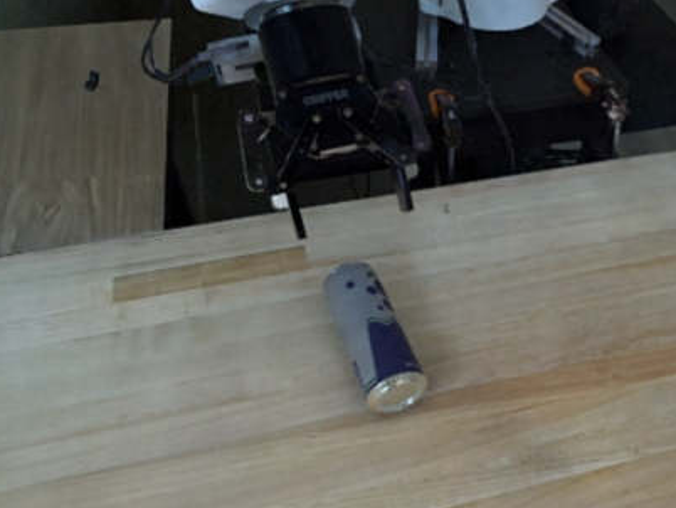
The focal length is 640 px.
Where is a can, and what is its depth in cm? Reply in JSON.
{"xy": [389, 386], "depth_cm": 50.9}
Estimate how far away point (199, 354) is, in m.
0.58
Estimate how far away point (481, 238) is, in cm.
67.9
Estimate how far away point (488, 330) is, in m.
0.61
